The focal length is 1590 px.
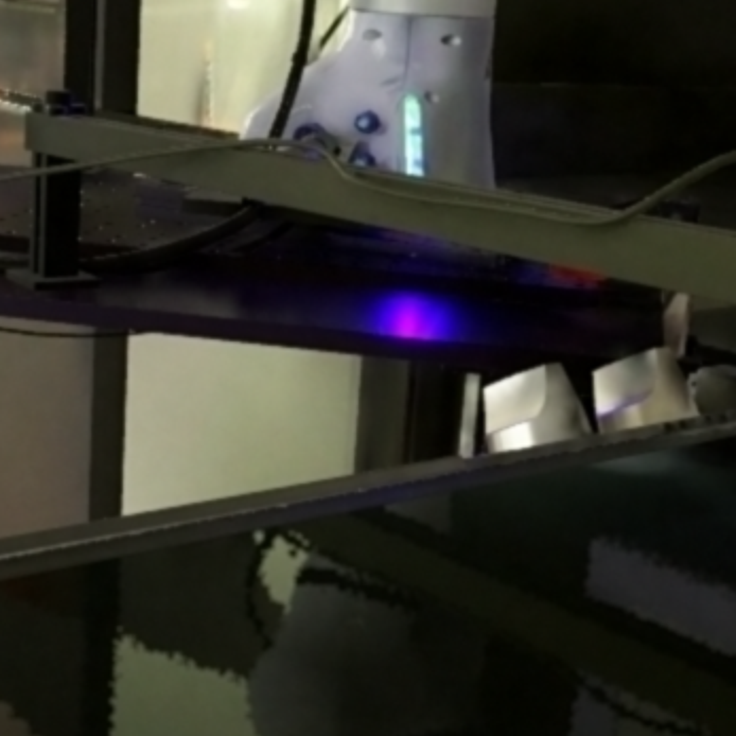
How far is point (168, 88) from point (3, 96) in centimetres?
52.0

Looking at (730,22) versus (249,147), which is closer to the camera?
(249,147)

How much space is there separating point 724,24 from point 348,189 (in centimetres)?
129.1

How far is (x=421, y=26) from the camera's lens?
45.47 inches

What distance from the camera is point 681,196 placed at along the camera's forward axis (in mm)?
1671

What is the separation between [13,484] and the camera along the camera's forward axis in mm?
2286

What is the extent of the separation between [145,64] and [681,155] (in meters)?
0.642

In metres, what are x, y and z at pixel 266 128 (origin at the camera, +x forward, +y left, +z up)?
(1.189, 0.076, 0.180)

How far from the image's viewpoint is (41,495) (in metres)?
2.213

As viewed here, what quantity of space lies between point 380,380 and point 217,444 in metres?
0.252

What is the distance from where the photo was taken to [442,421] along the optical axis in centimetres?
180.4

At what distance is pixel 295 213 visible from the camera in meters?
1.120

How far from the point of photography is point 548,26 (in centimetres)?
177.1

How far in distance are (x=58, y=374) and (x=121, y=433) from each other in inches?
4.76

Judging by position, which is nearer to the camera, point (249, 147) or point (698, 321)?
point (249, 147)

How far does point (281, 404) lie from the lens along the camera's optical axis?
178.3 cm

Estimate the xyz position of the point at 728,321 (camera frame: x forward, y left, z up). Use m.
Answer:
(1.884, -0.413, 0.054)

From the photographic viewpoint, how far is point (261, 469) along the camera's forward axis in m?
1.820

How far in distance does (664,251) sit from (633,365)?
0.148 m

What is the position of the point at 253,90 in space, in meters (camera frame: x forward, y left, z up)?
(1.753, 0.127, 0.308)
